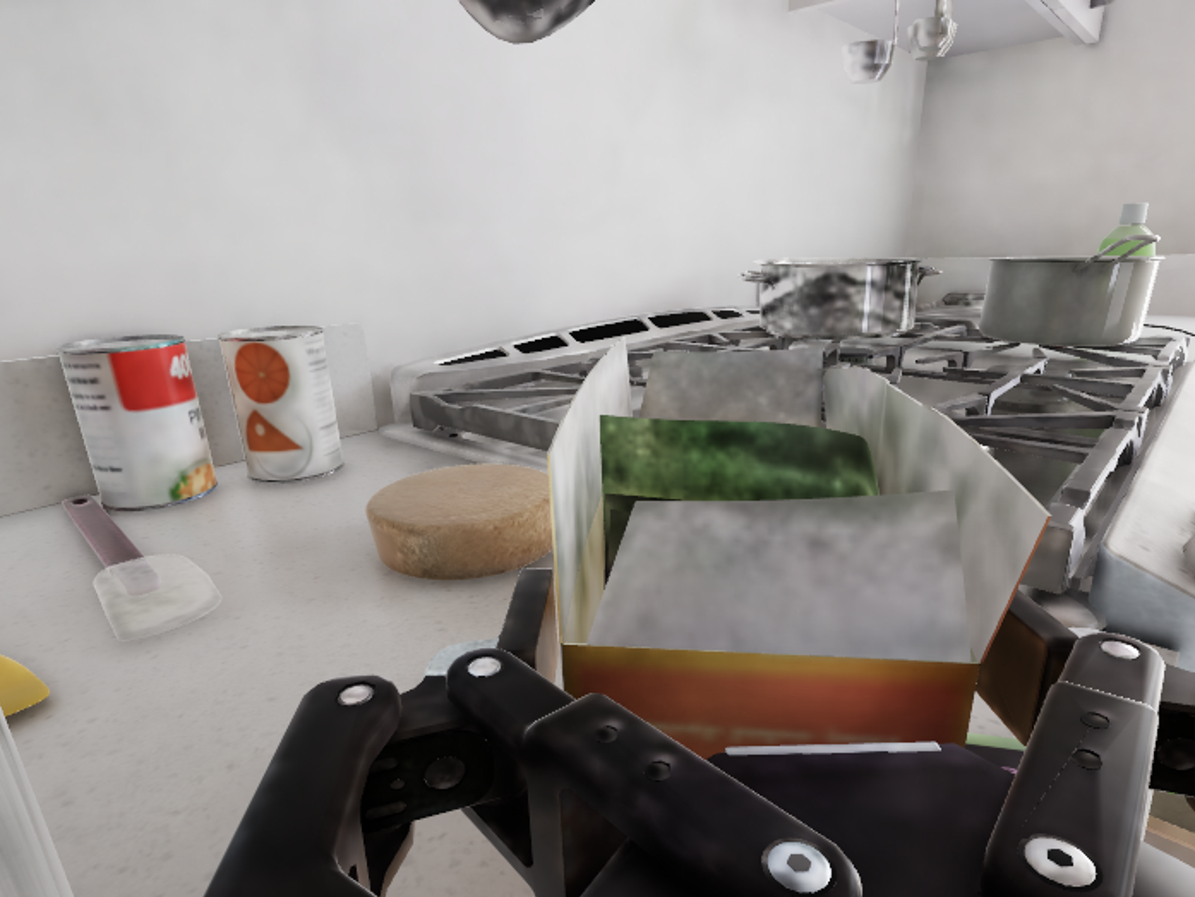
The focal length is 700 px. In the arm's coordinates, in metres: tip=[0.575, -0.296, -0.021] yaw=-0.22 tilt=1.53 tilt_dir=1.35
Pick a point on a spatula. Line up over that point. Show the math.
Spatula: pixel (143, 590)
Where the gripper would land: (726, 690)
Error right in the picture ≈ -0.266 m
Error up in the picture ≈ 0.175 m
Picture right, in the arm's axes = (cos(yaw), sin(yaw)) = (cos(-0.22), sin(-0.22)) = (0.976, -0.218)
Picture up, in the arm's axes = (-sin(yaw), cos(yaw)) = (0.218, 0.976)
Move = error right * picture right + error up * picture up = -0.266 * (0.976, -0.218) + 0.175 * (0.218, 0.976) = (-0.221, 0.229) m
New position = tip + move = (0.575, -0.296) + (-0.221, 0.229) = (0.354, -0.067) m
Distance to move = sqrt((-0.221)^2 + 0.229^2) = 0.318 m
Lined up before the move (within 0.02 m)? 0.318 >= 0.02, so no
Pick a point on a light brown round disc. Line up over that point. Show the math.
Light brown round disc: pixel (516, 529)
Where the gripper would land: (726, 690)
Error right in the picture ≈ -0.076 m
Error up in the picture ≈ 0.199 m
Picture right, in the arm's axes = (cos(yaw), sin(yaw)) = (cos(-0.22), sin(-0.22)) = (0.976, -0.218)
Picture up, in the arm's axes = (-sin(yaw), cos(yaw)) = (0.218, 0.976)
Move = error right * picture right + error up * picture up = -0.076 * (0.976, -0.218) + 0.199 * (0.218, 0.976) = (-0.031, 0.211) m
New position = tip + move = (0.575, -0.296) + (-0.031, 0.211) = (0.544, -0.085) m
Distance to move = sqrt((-0.031)^2 + 0.211^2) = 0.213 m
Lined up before the move (within 0.02 m)? 0.213 >= 0.02, so no
